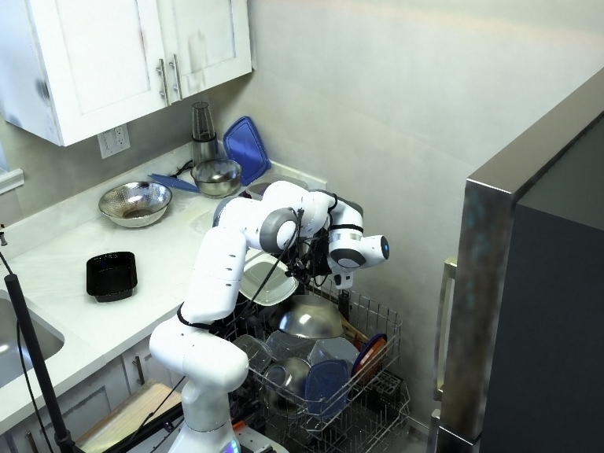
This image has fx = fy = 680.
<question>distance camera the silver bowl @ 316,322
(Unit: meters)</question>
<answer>2.33 metres</answer>
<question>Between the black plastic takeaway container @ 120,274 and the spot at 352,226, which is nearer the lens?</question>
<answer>the spot at 352,226</answer>
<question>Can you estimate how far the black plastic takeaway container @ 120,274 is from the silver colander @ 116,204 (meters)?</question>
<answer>0.41 metres</answer>
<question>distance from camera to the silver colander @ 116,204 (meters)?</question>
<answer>2.52 metres</answer>
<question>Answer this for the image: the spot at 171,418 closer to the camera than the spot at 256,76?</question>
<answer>yes</answer>
